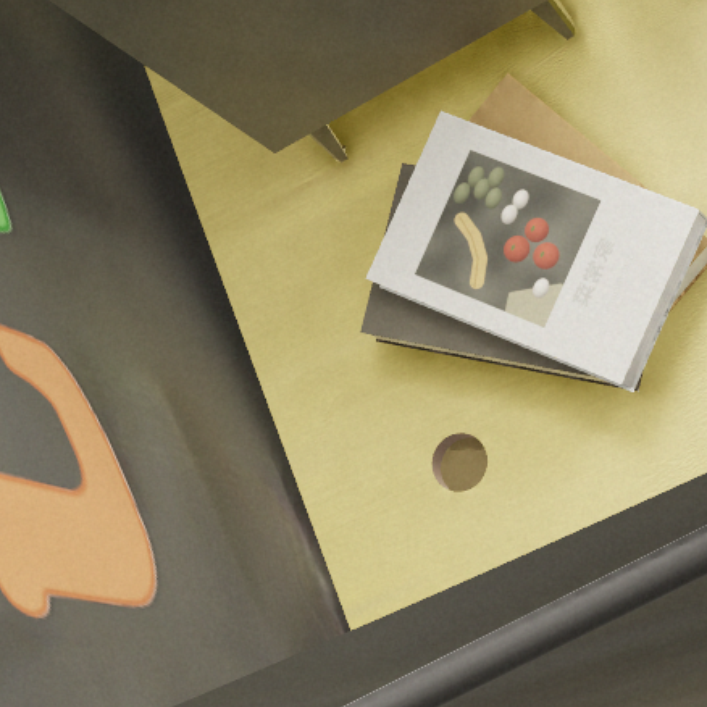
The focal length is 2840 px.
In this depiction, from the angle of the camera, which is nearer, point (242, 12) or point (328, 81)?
point (242, 12)

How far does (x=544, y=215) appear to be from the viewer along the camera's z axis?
2.54m

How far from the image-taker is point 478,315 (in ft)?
8.34

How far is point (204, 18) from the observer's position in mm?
2367

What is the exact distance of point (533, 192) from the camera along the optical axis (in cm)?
254.7

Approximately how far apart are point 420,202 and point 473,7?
0.602 ft

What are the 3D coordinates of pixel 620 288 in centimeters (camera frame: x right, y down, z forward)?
(23.5, -5.8, 249.7)

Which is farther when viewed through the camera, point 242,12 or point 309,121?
point 309,121

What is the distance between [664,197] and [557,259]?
0.11m

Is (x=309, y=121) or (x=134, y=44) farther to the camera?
(x=309, y=121)

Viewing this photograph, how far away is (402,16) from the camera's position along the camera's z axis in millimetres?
2501

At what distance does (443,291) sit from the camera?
8.399 ft

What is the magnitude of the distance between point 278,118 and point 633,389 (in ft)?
1.34

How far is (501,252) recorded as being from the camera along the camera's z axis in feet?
8.36

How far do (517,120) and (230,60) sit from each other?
1.083 ft

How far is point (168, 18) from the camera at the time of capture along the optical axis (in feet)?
7.69

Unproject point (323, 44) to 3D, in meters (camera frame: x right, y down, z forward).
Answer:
(-0.026, -0.270, 2.491)
